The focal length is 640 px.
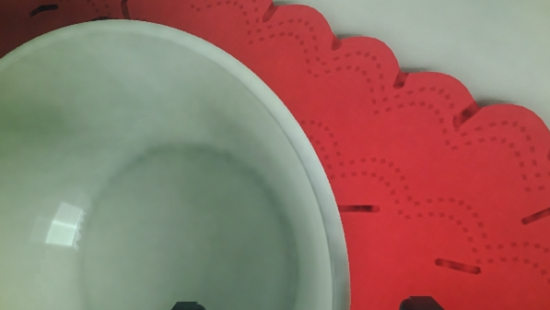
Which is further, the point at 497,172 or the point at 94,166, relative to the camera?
the point at 94,166

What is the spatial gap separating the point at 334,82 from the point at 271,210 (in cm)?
4.3

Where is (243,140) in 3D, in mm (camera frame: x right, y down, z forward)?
(-9, -4, 182)

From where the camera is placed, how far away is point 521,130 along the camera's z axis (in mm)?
171

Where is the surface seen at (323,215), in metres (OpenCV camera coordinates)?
(0.010, 0.013, 0.132)

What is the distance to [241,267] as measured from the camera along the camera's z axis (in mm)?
189

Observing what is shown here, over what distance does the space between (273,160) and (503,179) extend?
0.205 feet

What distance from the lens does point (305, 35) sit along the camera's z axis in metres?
0.20

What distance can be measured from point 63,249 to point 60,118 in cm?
4.6

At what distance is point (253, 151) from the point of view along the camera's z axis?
0.18 m

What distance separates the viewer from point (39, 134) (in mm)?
188

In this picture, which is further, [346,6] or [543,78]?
[346,6]

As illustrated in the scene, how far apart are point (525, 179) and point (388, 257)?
43mm

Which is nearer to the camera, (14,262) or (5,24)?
(14,262)

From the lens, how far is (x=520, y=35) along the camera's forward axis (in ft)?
0.58

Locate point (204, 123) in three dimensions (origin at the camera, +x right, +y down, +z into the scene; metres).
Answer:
(-0.021, -0.009, 0.187)

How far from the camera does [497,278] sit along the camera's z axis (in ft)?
0.56

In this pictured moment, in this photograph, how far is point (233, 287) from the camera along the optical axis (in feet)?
0.62

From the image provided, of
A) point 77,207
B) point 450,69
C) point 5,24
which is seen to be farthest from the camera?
point 5,24

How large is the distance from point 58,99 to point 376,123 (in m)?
0.09

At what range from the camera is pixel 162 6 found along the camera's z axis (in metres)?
0.21

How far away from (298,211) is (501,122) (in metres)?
0.06

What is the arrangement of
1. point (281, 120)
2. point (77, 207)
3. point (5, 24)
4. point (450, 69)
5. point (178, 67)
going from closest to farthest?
point (281, 120) → point (178, 67) → point (450, 69) → point (77, 207) → point (5, 24)
